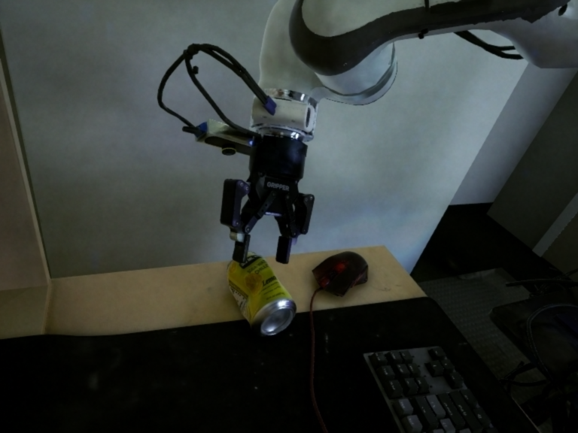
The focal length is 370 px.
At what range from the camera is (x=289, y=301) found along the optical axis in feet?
1.567

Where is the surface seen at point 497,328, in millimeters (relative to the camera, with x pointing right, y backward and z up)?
(981, -1734, -531)

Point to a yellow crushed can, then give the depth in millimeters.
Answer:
(247,289), 515 millimeters

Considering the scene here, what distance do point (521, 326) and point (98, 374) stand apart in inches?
27.48

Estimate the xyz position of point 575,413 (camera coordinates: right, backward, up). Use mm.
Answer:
(478, -614, -330)

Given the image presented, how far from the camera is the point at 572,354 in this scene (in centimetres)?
65.1

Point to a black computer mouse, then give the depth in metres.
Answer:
(349, 265), 0.610 metres

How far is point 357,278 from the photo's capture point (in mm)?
602

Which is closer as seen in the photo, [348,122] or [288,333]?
[288,333]

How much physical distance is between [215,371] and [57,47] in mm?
592

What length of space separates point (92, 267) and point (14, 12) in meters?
0.567

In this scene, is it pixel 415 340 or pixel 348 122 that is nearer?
pixel 415 340

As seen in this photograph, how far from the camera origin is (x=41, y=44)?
2.016 feet

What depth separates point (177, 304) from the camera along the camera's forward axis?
1.698ft

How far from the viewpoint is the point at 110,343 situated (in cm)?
44.3

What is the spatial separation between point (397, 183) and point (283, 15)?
30.21 inches

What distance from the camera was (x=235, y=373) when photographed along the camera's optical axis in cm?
44.9

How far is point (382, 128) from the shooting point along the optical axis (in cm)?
97.9

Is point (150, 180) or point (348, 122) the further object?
point (348, 122)
